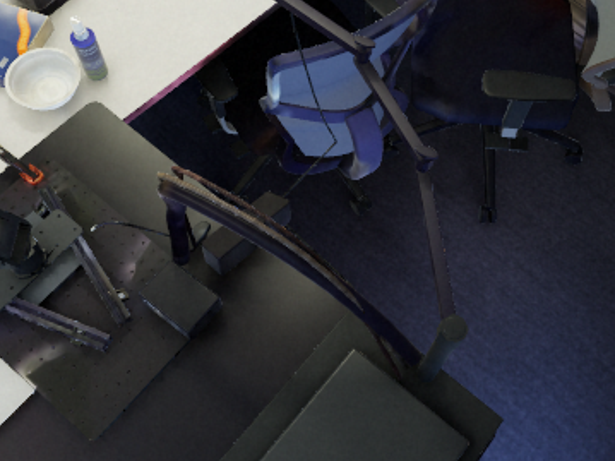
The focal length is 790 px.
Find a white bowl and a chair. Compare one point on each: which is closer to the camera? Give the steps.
White bowl: pixel (59, 76), depth ≈ 176.0 cm
Chair: pixel (459, 52), depth ≈ 224.1 cm
Depths: 176.0 < 224.1
Closer to the camera: white bowl
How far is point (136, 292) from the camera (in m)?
1.398
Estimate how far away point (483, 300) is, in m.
2.412
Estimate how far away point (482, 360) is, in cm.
232.4
